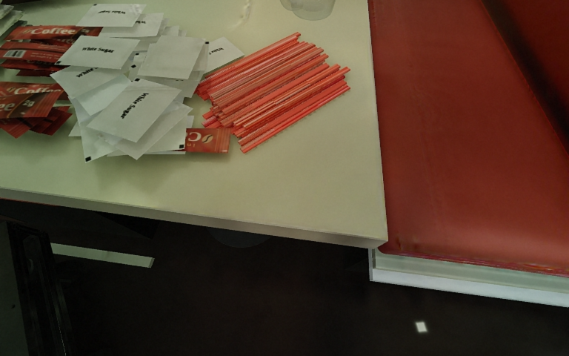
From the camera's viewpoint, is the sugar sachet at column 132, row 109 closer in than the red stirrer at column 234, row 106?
Yes

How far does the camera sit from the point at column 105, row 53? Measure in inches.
7.8

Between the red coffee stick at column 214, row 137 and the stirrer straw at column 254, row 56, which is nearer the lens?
red coffee stick

